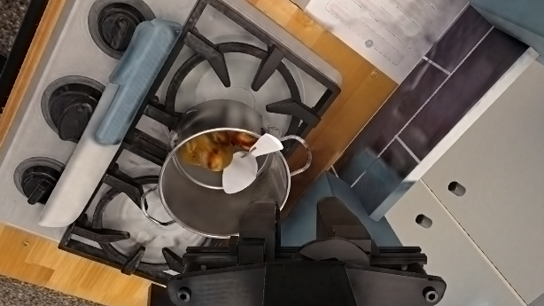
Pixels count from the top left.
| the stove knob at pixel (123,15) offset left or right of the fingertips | left by 119 millimetres |
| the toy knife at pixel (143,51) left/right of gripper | left |
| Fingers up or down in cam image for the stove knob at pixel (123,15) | up |
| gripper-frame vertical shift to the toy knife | up by 89 millimetres |
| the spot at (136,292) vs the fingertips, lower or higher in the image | lower |
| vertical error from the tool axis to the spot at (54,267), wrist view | down by 126 millimetres |
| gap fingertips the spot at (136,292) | 320 millimetres |
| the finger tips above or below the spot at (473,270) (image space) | above |
